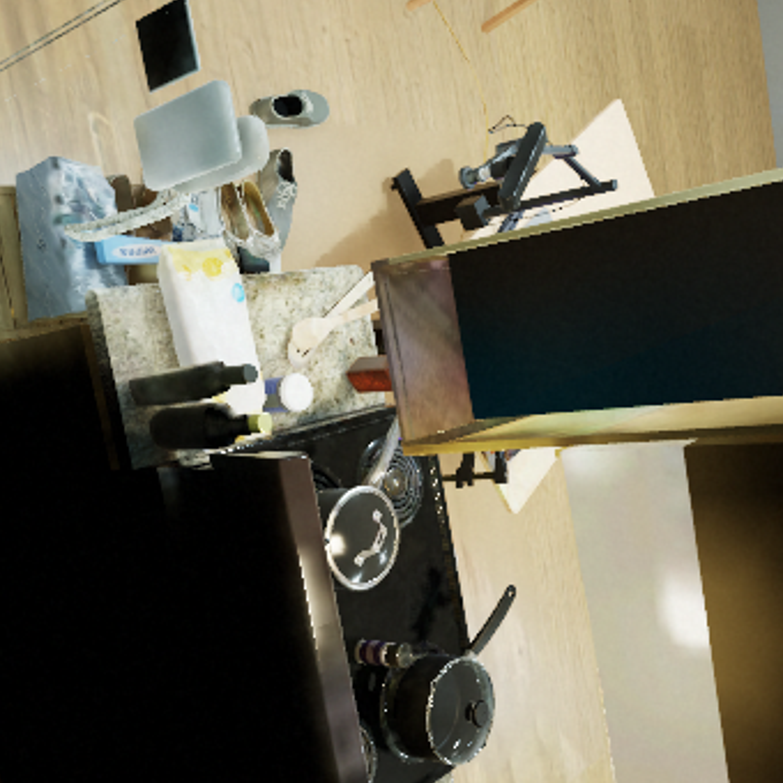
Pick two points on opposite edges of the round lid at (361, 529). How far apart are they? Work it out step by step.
True span: about 17.6 cm
Opposite edges: (361, 486), (361, 588)
Span in pixels = 588 - 486 = 102 px
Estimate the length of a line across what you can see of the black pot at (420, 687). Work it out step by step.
True span: about 19.6 cm
Opposite edges: (417, 757), (431, 654)
Span in pixels = sqrt((431 - 417)^2 + (757 - 654)^2) = 104 px
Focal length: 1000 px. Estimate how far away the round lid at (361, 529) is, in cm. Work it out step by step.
Depth = focal length * true span / span in pixels = 1000 * 17.6 / 102 = 172.5 cm
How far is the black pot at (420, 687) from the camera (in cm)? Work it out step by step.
Depth = focal length * true span / span in pixels = 1000 * 19.6 / 104 = 188.5 cm
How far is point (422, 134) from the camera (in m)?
3.479
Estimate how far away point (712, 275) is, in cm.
94.0
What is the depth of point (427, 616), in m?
2.031
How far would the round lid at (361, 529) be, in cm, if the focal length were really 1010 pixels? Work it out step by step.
Depth = focal length * true span / span in pixels = 1010 * 17.6 / 102 = 174.3 cm
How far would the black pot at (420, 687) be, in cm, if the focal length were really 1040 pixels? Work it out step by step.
Depth = focal length * true span / span in pixels = 1040 * 19.6 / 104 = 196.0 cm
